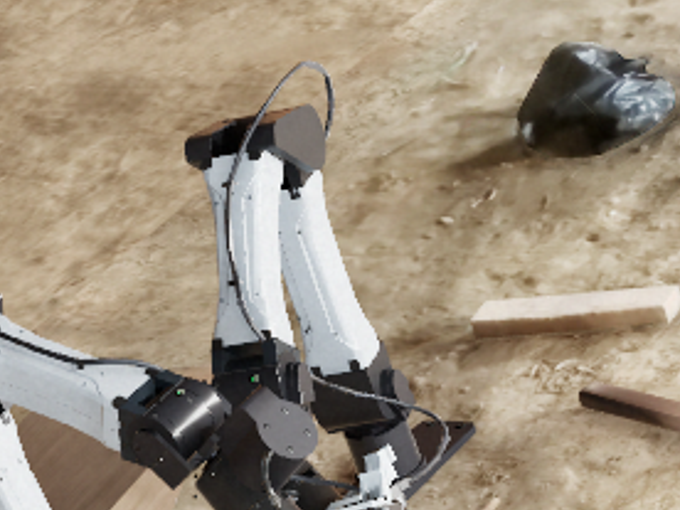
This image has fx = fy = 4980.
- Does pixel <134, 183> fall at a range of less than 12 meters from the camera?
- Yep.
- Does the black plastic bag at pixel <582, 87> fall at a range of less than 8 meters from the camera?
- Yep.
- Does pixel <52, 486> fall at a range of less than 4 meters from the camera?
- Nope.
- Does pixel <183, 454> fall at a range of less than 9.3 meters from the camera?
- Yep.
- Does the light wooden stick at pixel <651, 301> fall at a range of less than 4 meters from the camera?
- Nope.
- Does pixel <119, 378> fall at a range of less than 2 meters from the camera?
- Nope.
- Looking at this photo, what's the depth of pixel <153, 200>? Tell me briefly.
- I'd estimate 5.64 meters.
